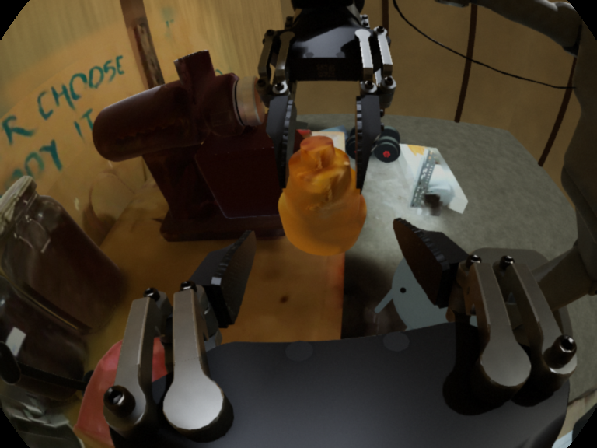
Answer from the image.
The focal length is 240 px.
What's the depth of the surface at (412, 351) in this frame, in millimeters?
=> Depth: 40 millimeters.
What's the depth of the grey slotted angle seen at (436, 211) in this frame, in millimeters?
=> Depth: 1239 millimeters.
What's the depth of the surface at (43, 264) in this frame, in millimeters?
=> Depth: 151 millimeters.
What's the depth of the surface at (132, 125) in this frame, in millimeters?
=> Depth: 214 millimeters.
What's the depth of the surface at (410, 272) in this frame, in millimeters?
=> Depth: 603 millimeters.
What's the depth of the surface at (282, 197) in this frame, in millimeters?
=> Depth: 151 millimeters.
